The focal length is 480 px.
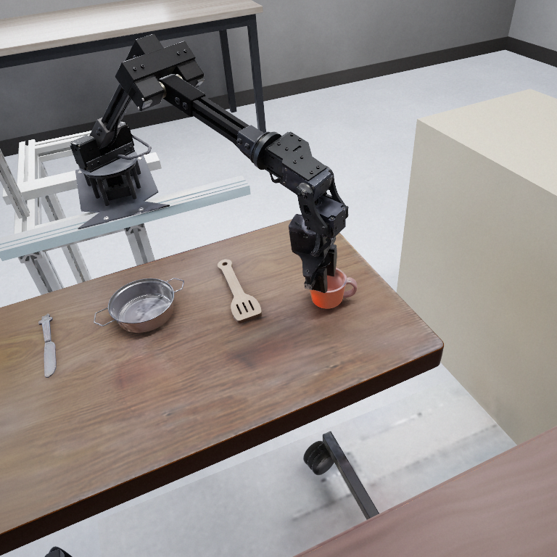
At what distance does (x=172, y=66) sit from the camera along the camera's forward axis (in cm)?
63.2

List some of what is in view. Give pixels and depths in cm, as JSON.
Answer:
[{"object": "slotted wooden utensil", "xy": [230, 275], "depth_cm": 79.7}, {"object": "silver pot", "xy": [150, 304], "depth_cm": 76.7}, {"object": "silver knife", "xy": [49, 347], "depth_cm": 71.0}]

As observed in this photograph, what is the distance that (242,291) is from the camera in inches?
30.05

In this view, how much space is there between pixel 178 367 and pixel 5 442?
0.226m

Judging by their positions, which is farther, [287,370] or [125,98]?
[125,98]

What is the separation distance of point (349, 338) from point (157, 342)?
278 mm

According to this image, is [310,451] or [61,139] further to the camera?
[310,451]

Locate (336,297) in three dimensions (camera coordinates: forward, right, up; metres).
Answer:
(0.714, 0.086, -0.028)

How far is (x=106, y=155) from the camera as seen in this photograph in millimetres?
841

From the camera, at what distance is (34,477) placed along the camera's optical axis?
557 millimetres

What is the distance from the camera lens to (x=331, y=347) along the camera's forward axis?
2.218ft

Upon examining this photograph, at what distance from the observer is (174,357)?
2.234ft

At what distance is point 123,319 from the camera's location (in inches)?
29.37

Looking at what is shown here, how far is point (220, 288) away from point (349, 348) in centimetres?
24.1

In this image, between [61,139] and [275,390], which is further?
[61,139]

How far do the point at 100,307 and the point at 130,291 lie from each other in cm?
5.5

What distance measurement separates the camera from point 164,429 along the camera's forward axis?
1.947ft

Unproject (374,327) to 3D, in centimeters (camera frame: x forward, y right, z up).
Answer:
(69.9, 13.9, -7.1)
